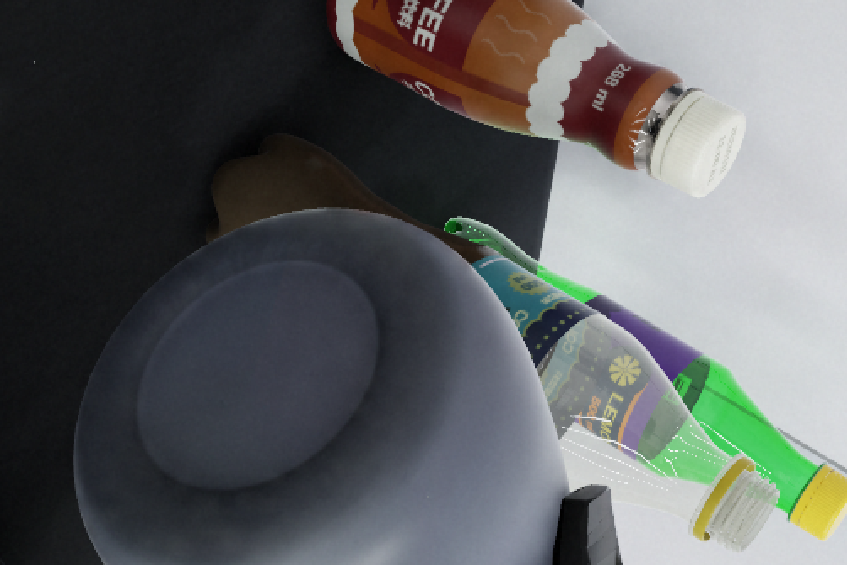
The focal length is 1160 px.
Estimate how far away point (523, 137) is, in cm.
63.7
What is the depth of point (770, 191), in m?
0.60
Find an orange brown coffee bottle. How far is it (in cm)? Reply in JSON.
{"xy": [500, 54], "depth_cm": 41.2}
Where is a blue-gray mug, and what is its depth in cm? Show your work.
Position in the image: (291, 432)
Edges: (96, 550), (546, 400)
Apparent size = √((546 - 96)² + (550 - 400)²) = 474 px
Actual size ≈ 8.6 cm
Depth = focal length · actual size / apparent size = 1160 · 8.6 / 474 = 21.0 cm
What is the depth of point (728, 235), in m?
0.63
